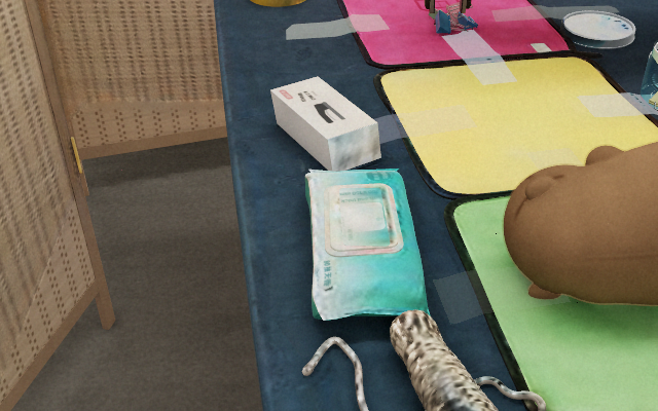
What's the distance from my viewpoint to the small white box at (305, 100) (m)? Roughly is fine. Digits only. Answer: 0.9
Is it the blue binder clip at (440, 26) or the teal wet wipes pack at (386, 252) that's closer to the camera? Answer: teal wet wipes pack
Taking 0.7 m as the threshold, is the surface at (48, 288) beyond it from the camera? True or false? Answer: true
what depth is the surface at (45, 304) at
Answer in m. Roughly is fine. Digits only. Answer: 1.4
